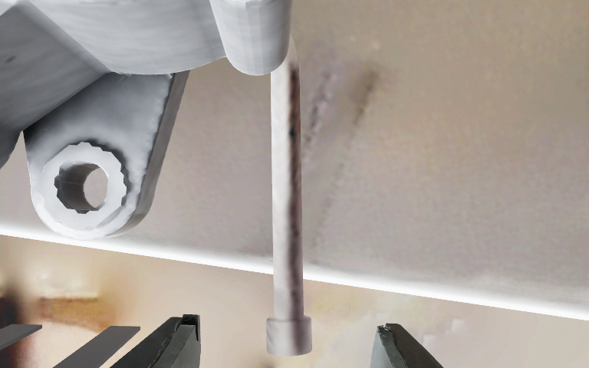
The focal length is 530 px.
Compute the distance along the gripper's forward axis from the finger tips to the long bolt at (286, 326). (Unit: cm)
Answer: 5.9 cm
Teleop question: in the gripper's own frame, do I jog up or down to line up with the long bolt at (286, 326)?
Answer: Down
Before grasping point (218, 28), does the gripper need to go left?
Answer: Yes
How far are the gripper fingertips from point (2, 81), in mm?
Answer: 80 mm
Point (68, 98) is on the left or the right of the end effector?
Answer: Left
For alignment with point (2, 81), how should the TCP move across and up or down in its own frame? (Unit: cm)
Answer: 6.0 cm to the left / 3.9 cm up
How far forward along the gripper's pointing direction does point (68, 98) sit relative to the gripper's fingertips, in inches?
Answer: 2.3 in
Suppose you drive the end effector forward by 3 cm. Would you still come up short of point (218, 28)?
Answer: Yes
